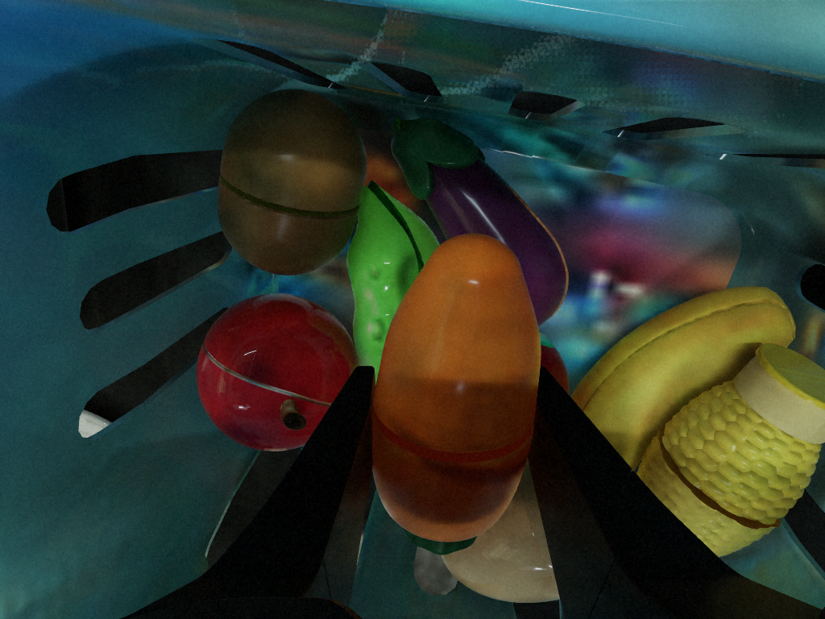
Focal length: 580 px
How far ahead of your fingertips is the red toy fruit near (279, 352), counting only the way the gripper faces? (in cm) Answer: 3.6
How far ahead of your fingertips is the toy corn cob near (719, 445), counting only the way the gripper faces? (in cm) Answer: 0.7
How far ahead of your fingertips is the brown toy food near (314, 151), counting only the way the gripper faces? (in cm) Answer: 5.8
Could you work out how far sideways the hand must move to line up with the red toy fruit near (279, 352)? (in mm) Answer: 48 left
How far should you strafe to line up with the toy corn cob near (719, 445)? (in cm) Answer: 7.8 right
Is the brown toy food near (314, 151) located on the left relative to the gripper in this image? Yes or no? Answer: yes
